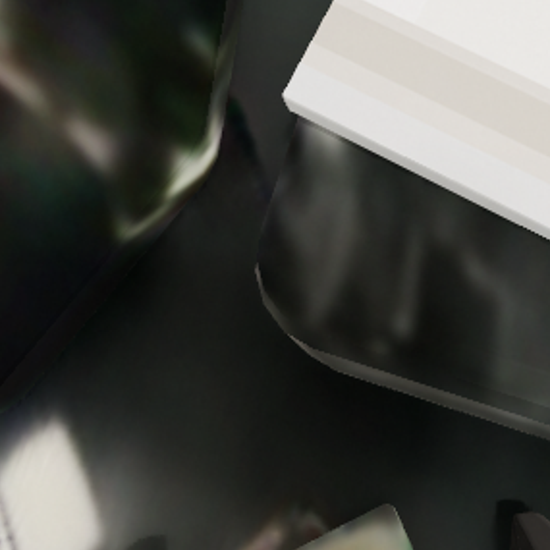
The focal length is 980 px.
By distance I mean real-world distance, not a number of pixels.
the spot at pixel (263, 240)–the spot at pixel (475, 97) distance:
2.8 cm.
the spot at pixel (475, 97) depth from viewpoint:
10.3 cm.
line length the spot at pixel (70, 74) to the spot at pixel (107, 265):
2.4 cm.
the spot at pixel (93, 294) camera range:
12.3 cm.
farther target (the spot at pixel (541, 155), the spot at pixel (107, 265)):
The spot at pixel (107, 265).
